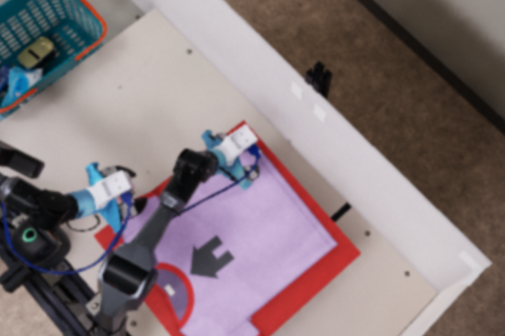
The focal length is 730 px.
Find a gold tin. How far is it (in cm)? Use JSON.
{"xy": [37, 55], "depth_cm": 209.0}
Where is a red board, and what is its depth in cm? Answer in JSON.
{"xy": [308, 290], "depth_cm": 170.5}
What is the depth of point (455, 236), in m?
1.47
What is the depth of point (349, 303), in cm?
180.4
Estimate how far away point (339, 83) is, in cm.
291.2
